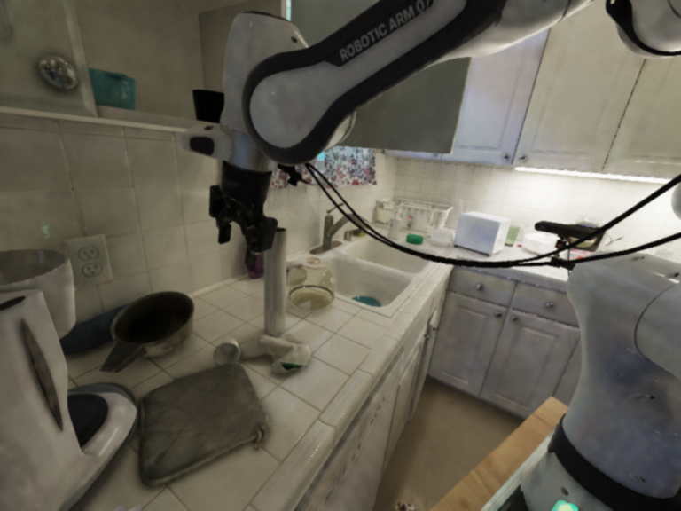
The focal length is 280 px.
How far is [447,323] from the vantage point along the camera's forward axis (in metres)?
1.632

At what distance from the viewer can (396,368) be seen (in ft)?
2.593

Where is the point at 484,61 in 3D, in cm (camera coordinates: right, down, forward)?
(76.6, -103.1, 147.4)

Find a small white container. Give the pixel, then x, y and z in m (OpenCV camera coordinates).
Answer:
(229, 354), at (-0.260, 0.231, 0.647)

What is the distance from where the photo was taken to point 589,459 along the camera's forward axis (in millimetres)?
341

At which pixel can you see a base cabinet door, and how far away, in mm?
[529, 365], 1458 mm

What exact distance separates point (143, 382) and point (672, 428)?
0.795m

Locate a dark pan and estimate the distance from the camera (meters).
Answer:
[160,318], 0.709 meters

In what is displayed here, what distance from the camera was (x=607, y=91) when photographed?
1.275m

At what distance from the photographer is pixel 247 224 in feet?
1.500

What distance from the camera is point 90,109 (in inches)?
13.91

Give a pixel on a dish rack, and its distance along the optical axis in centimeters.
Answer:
(388, 212), 189.7 centimeters

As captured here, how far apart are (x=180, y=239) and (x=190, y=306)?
22.3cm

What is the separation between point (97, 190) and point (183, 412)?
0.515m

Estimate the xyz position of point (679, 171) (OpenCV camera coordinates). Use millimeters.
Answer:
(1498, -370, 1224)

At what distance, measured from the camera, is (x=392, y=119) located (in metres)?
0.510

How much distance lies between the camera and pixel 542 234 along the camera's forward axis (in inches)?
65.34

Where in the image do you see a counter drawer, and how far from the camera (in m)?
(504, 286), 1.424 m

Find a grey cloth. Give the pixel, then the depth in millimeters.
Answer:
[179, 424], 466 millimeters

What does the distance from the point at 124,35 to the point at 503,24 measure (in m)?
0.746

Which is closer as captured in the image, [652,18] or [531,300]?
[652,18]

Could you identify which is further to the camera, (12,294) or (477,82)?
(477,82)

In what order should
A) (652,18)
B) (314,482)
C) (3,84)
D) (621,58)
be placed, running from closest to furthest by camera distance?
(652,18) < (3,84) < (314,482) < (621,58)
